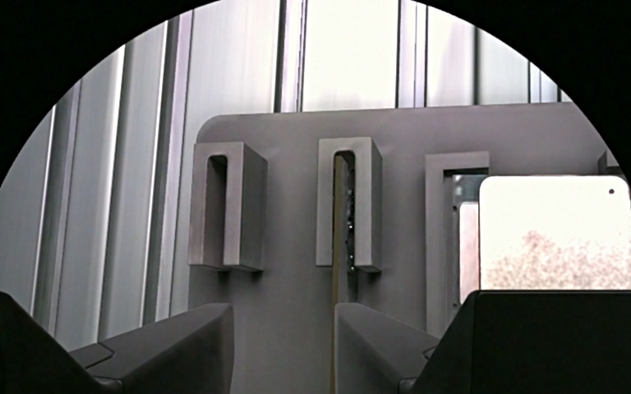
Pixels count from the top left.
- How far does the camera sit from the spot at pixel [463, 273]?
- 18.7 cm
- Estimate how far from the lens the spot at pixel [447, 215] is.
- 19.5 cm
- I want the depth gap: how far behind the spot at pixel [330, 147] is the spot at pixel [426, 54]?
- 3.2 cm
